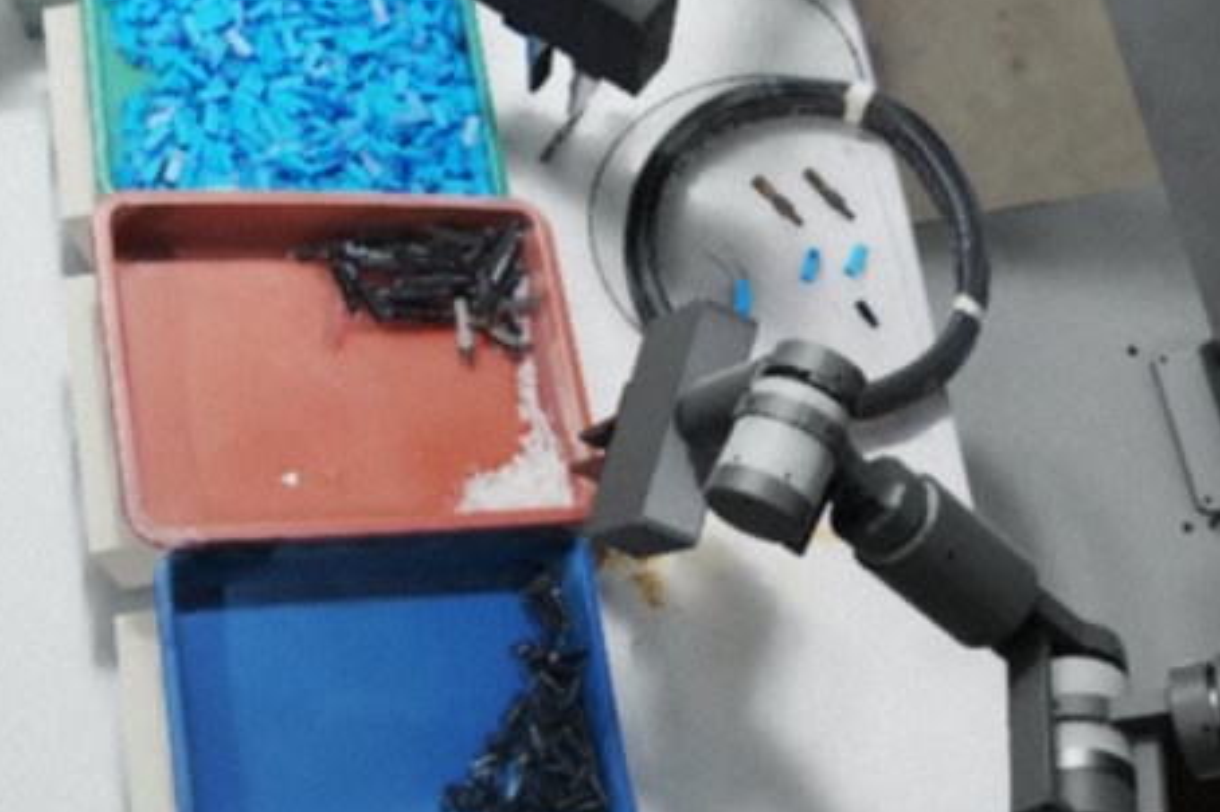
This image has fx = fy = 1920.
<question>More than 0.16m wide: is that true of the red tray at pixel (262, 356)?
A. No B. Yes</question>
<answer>B.</answer>
